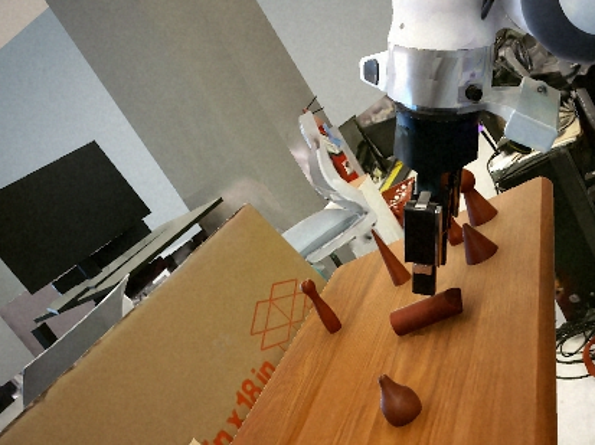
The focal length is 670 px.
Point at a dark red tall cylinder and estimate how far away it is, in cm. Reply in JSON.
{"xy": [427, 314], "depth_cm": 65.6}
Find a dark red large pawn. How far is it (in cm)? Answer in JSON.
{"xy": [477, 205], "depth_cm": 84.1}
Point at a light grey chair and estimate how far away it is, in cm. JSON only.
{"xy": [337, 228], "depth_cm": 256.6}
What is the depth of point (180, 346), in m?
0.739
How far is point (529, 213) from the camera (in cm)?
79.1
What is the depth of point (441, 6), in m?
0.507
